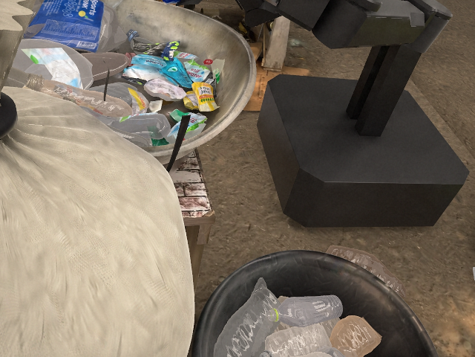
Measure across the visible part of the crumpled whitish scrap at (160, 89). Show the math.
True size ≈ 8.6 cm
Opposite edges: (146, 83), (183, 98)
Apparent size = sqrt((183 - 146)^2 + (98 - 83)^2) = 40 px
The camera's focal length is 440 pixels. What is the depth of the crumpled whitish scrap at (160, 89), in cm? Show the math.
Distance from the camera = focal length * true size / apparent size = 440 * 8.6 / 40 = 94.6 cm
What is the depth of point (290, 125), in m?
1.489
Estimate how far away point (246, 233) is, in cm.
143.2
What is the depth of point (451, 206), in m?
1.708
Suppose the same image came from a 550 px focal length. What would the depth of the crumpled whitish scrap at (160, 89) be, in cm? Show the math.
Distance from the camera = focal length * true size / apparent size = 550 * 8.6 / 40 = 118.2 cm
